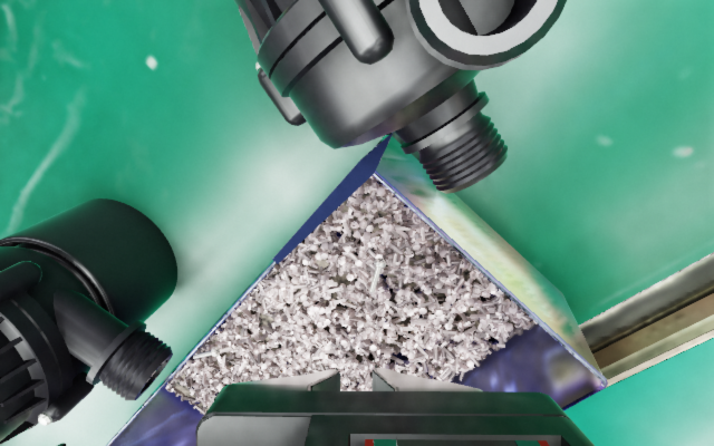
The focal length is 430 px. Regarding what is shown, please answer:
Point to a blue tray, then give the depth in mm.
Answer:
(556, 361), 182 mm

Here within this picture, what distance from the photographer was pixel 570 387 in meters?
0.166

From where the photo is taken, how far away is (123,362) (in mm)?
174

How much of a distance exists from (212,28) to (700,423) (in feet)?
0.897

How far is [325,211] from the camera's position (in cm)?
14.9

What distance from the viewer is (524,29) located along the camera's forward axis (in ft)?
0.232

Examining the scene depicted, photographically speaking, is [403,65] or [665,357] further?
[665,357]

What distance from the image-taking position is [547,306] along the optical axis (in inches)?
6.76

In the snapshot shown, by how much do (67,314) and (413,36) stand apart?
173 mm

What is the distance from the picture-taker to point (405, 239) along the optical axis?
198 millimetres

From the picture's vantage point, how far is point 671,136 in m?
0.173

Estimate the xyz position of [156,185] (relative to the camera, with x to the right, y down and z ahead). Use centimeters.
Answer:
(-10.8, -2.0, 23.1)

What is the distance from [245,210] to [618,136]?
0.577 feet

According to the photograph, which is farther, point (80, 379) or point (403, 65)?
point (80, 379)

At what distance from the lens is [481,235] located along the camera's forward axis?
17.8 cm

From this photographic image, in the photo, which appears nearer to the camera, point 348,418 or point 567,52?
point 348,418

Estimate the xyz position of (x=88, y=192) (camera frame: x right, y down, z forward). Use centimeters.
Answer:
(-15.1, -1.7, 24.2)

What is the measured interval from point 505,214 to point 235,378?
181 mm
